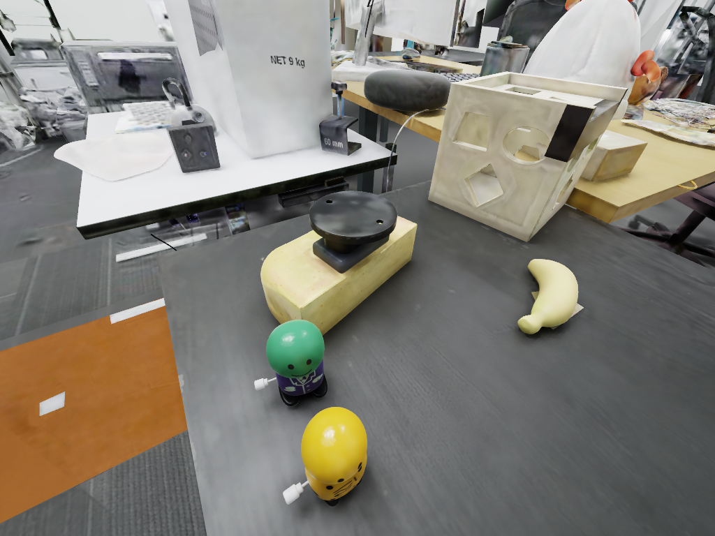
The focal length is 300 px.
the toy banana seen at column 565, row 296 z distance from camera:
244 mm
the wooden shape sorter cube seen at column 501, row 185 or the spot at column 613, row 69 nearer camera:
the wooden shape sorter cube seen at column 501, row 185
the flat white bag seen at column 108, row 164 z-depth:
674 mm
